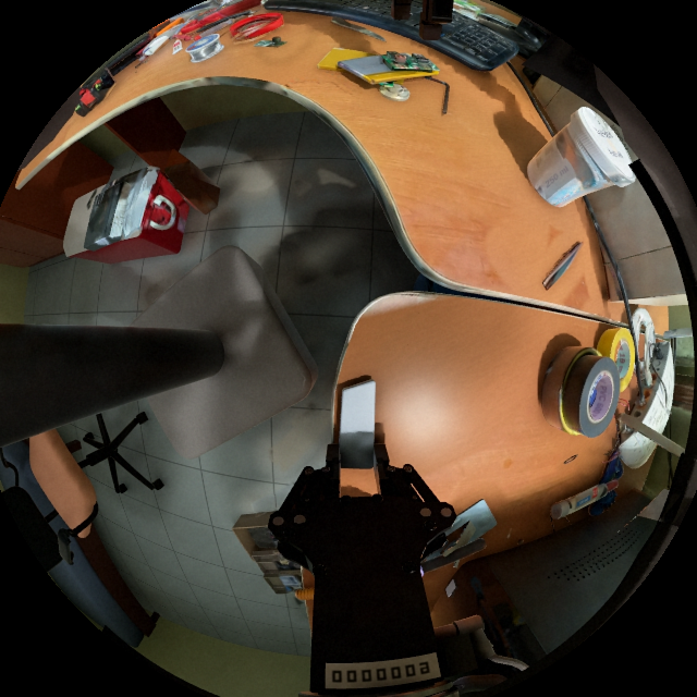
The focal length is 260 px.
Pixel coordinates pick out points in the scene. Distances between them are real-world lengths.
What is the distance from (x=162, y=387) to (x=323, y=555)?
1.446 feet

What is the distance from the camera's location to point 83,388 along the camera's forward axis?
18.8cm

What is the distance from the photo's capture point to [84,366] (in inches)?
7.57

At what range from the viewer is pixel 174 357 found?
1.316 ft

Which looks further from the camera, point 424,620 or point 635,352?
point 635,352

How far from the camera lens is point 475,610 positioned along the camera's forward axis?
4.87 inches

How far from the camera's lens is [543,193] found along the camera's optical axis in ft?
0.570

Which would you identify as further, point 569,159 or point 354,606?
point 569,159

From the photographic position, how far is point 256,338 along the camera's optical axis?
62.6 cm

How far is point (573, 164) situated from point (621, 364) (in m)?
0.210

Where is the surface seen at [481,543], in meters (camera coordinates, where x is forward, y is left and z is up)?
(0.153, -0.112, -0.163)

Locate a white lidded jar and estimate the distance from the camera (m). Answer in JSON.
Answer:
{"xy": [560, 160], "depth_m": 0.128}

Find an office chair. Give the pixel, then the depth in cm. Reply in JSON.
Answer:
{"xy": [107, 449], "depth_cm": 75.6}

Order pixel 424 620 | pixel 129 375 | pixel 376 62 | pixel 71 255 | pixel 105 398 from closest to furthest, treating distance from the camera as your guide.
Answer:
pixel 424 620
pixel 376 62
pixel 105 398
pixel 129 375
pixel 71 255

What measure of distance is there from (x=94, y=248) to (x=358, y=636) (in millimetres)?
1058

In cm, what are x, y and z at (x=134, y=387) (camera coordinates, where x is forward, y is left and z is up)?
(29.3, 32.2, -5.8)

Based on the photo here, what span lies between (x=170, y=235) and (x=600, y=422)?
1175 millimetres

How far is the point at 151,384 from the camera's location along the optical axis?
34.0 cm

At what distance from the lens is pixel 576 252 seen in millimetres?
181
